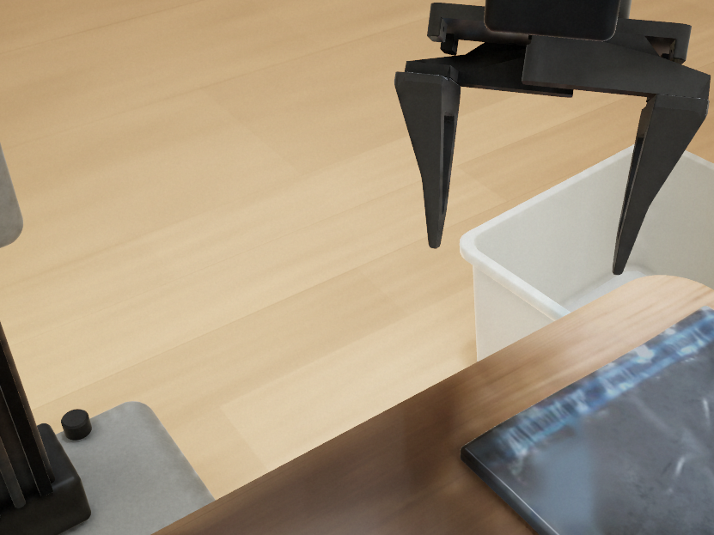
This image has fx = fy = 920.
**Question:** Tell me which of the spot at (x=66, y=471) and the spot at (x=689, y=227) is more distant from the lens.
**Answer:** As for the spot at (x=66, y=471) and the spot at (x=689, y=227), the farther away is the spot at (x=689, y=227).

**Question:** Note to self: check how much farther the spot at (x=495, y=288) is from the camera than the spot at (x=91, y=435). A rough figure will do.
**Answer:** The spot at (x=495, y=288) is more remote from the camera than the spot at (x=91, y=435) by 0.2 m.

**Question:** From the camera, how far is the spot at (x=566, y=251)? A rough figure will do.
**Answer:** The spot at (x=566, y=251) appears at a camera distance of 1.8 m.

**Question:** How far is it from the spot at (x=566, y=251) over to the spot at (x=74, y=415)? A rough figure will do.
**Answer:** The vector from the spot at (x=566, y=251) to the spot at (x=74, y=415) has a length of 1.0 m.

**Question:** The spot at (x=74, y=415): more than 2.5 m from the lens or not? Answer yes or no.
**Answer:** No

